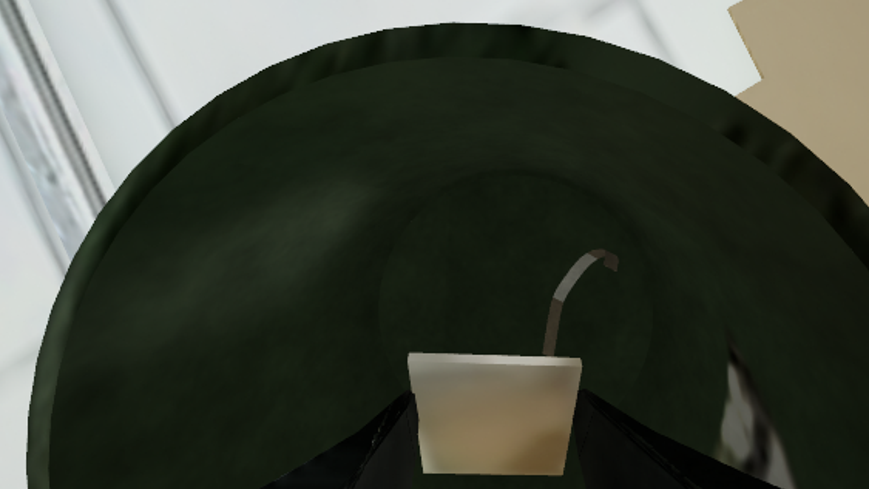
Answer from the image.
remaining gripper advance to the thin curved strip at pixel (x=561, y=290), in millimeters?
120 millimetres
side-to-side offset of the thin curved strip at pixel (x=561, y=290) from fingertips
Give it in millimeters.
right: 44 millimetres
